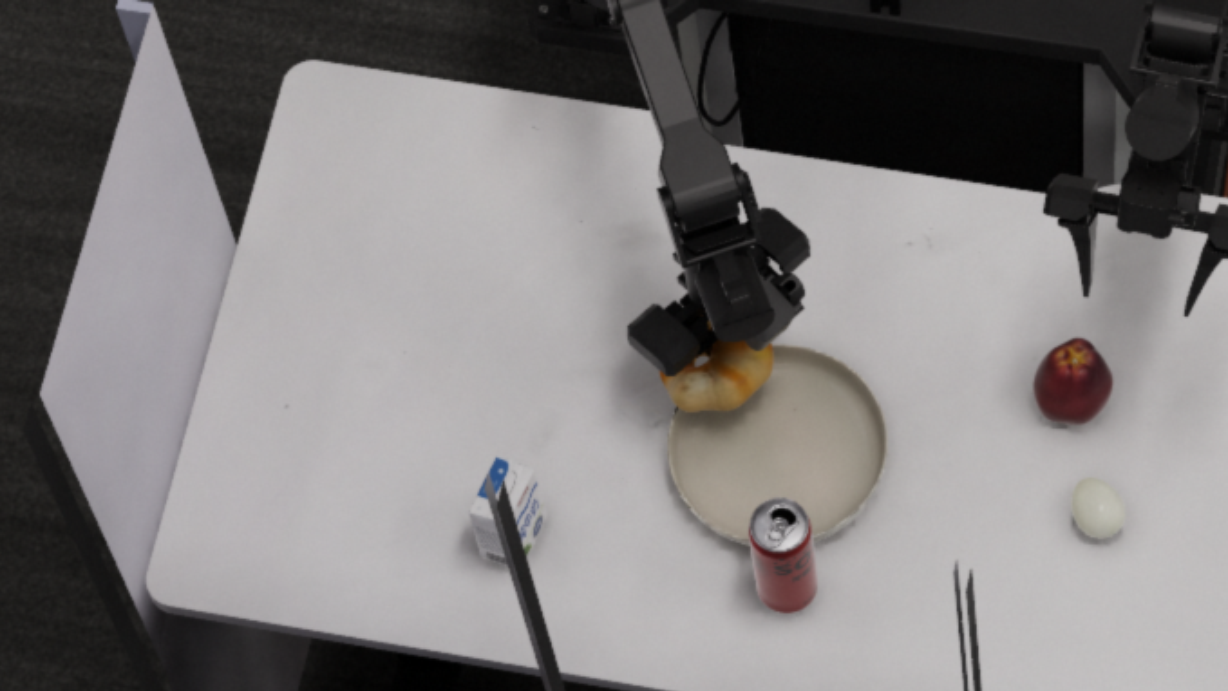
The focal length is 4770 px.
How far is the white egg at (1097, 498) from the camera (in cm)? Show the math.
True span: about 5.6 cm
Edges: (1097, 477), (1097, 537)
Apparent span = 537 - 477 = 60 px
Distance = focal length * true span / apparent span = 4770 * 5.6 / 60 = 445.2 cm
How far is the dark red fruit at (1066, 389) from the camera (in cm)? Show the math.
True span: about 8.3 cm
Edges: (1041, 415), (1101, 355)
Apparent span = sqrt((1101 - 1041)^2 + (415 - 355)^2) = 85 px
Distance = focal length * true span / apparent span = 4770 * 8.3 / 85 = 465.8 cm
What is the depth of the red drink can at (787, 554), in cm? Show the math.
True span: about 5.8 cm
Edges: (752, 559), (815, 551)
Apparent span = sqrt((815 - 752)^2 + (559 - 551)^2) = 64 px
Distance = focal length * true span / apparent span = 4770 * 5.8 / 64 = 432.3 cm
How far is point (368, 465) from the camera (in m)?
4.533
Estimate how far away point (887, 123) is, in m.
4.948
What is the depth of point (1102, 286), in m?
4.555
